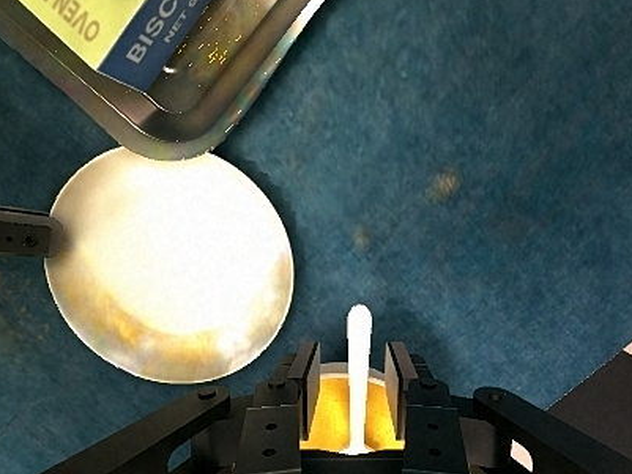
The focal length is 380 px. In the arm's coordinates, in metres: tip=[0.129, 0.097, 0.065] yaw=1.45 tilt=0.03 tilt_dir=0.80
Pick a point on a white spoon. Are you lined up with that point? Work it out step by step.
White spoon: at (360, 375)
Spot straight below the gripper: (351, 344)
Gap right in the picture ≈ 0.004 m
Gap up in the picture ≈ -0.017 m
Picture right, in the arm's axes = (cos(yaw), sin(yaw)) = (cos(1.45), sin(1.45)) = (0.121, 0.993)
Picture up, in the arm's axes = (-sin(yaw), cos(yaw)) = (-0.993, 0.121)
Move = gap right × picture right + gap up × picture up = 0.004 × (0.121, 0.993) + (-0.017) × (-0.993, 0.121) = (0.017, 0.002) m
New position = tip + move = (0.129, 0.097) + (0.017, 0.002) = (0.146, 0.099) m
Distance to move = √(0.017² + 0.002²) = 0.017 m
Lined up (within 0.02 m)? 0.017 < 0.02, so yes
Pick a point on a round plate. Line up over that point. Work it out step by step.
Round plate: at (215, 262)
Spot straight below the gripper: (351, 344)
Gap right in the picture ≈ -0.081 m
Gap up in the picture ≈ 0.030 m
Picture right, in the arm's axes = (cos(yaw), sin(yaw)) = (cos(1.45), sin(1.45)) = (0.121, 0.993)
Picture up, in the arm's axes = (-sin(yaw), cos(yaw)) = (-0.993, 0.121)
Move = gap right × picture right + gap up × picture up = -0.081 × (0.121, 0.993) + 0.030 × (-0.993, 0.121) = (-0.040, -0.077) m
New position = tip + move = (0.129, 0.097) + (-0.040, -0.077) = (0.089, 0.020) m
Distance to move = √((-0.040)² + (-0.077)²) = 0.087 m
Lined up already (within 0.02 m)? 0.087 ≥ 0.02, so no
